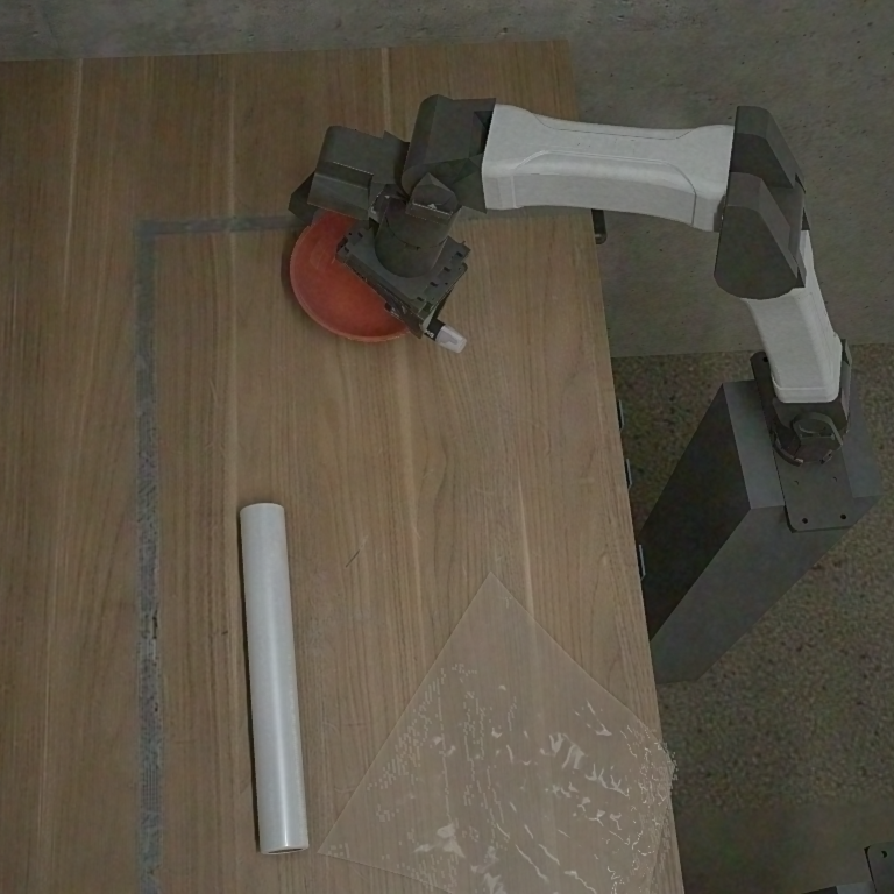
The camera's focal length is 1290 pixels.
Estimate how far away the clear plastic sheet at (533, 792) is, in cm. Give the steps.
Physical size ≈ 26.1 cm
Edges: (404, 712), (654, 866)
Size in pixels = √((654 − 404)² + (866 − 712)²) = 294 px
Depth = focal length × physical size ÷ size in pixels = 1290 × 26.1 ÷ 294 = 114.5 cm
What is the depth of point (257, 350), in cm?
131.6
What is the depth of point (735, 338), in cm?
227.1
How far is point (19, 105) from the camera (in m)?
1.41
